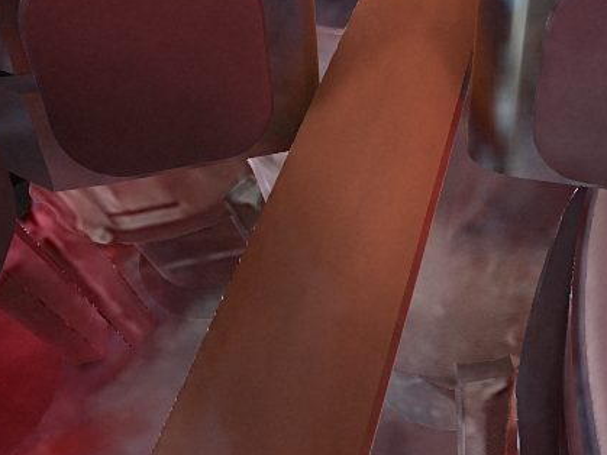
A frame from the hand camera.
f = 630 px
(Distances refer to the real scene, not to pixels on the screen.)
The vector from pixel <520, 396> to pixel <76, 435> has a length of 100.6 cm.
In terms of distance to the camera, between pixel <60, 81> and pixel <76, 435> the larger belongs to pixel <76, 435>.
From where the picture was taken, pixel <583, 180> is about 8.8 cm away.
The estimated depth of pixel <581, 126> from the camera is 8.5 cm.
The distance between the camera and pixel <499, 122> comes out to 9.3 cm.
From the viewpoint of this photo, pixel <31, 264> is 94.8 cm away.
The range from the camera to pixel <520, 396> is 17.8 cm.
